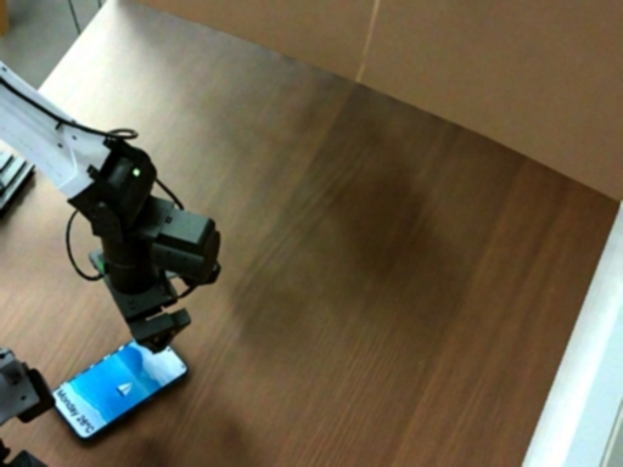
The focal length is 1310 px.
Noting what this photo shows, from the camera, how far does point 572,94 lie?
1.742 meters

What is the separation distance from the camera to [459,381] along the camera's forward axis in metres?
1.656

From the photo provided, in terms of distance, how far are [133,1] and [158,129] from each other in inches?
9.50

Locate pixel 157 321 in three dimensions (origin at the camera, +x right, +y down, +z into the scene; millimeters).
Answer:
(-173, 99, 1473)

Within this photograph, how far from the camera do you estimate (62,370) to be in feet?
5.242

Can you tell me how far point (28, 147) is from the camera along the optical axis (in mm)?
1312

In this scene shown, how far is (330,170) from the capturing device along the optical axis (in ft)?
5.956

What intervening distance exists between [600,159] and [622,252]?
30.7 cm

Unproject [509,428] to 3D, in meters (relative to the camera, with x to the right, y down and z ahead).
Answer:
(0.245, 0.242, 1.627)

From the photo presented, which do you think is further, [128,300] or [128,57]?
[128,57]

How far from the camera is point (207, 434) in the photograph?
1.574m

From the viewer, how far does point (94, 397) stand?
1573 millimetres

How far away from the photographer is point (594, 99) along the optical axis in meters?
1.729

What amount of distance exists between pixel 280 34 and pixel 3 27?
3.681 feet

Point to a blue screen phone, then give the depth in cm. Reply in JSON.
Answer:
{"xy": [119, 378], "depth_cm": 159.0}

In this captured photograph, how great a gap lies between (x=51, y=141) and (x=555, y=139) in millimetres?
789

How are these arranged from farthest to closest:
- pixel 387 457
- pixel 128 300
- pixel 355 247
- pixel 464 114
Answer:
pixel 464 114
pixel 355 247
pixel 387 457
pixel 128 300

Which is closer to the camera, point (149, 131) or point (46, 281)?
point (46, 281)
